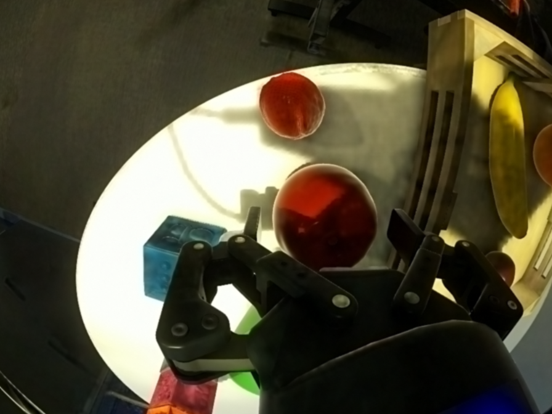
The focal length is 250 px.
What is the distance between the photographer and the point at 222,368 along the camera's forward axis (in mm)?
69

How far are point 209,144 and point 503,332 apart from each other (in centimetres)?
21.8

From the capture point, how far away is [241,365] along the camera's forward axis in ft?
0.23

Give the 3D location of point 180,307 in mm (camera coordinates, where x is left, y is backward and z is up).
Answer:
(31, -75, -32)

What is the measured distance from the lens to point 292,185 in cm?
16.1

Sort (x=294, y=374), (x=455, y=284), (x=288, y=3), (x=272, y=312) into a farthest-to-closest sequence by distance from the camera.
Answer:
(x=288, y=3) → (x=455, y=284) → (x=272, y=312) → (x=294, y=374)

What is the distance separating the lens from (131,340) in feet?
0.99

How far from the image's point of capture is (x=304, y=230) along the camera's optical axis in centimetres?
14.3

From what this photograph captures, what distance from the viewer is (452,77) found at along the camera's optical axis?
0.13m

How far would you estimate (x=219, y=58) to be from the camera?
3.497 ft

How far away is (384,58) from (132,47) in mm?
1298

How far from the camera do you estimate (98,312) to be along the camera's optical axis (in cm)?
28.2

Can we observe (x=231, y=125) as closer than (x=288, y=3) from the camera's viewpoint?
Yes

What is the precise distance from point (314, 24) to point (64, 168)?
70.38 inches

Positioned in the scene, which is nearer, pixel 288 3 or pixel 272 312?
pixel 272 312

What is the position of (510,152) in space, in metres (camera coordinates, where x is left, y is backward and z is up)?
(-0.201, -0.149, 0.049)

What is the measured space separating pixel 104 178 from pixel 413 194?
5.303ft
